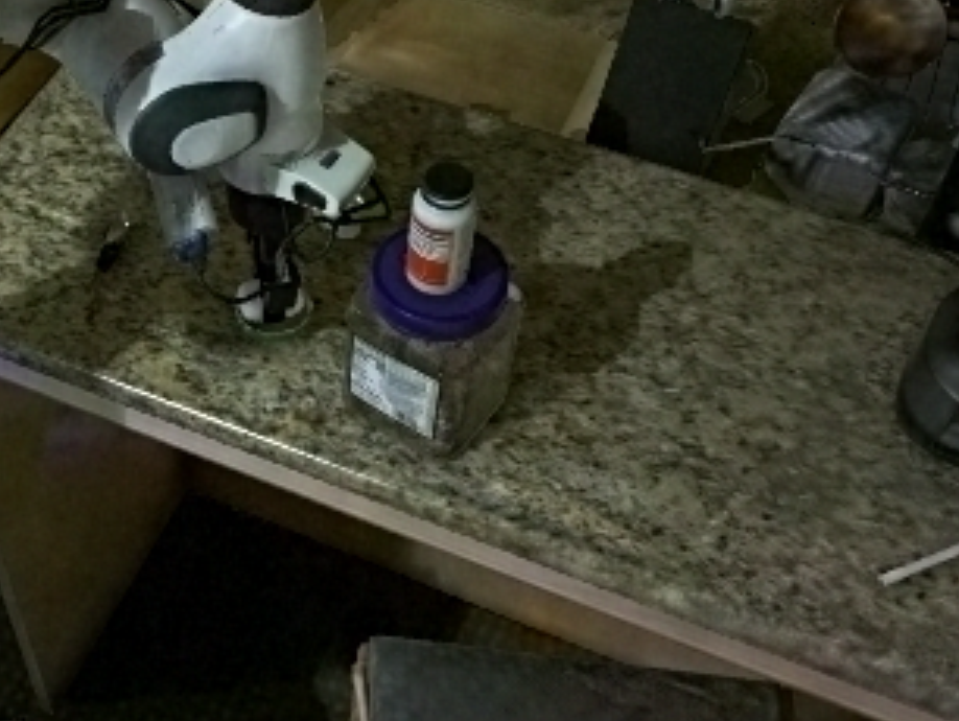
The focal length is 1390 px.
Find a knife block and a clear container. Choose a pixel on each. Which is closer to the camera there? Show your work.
Knife block: at (672, 73), depth ≈ 147.9 cm
Clear container: at (468, 377), depth ≈ 113.6 cm
Compare the depths: 113.6 < 147.9
Closer to the camera: clear container
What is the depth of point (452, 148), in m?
1.48
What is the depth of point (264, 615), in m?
2.22
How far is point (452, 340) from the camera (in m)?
1.12
